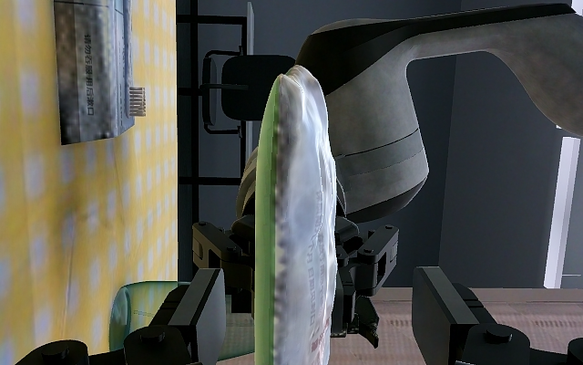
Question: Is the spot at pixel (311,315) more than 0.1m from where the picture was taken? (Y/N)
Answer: Y

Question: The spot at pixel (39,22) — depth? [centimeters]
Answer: Its depth is about 35.3cm.

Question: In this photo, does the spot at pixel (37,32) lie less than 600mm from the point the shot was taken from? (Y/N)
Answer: Y

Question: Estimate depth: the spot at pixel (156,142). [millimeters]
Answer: Around 724mm.

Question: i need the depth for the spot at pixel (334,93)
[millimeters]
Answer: 438mm.

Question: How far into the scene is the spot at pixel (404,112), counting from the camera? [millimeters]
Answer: Somewhere near 449mm.

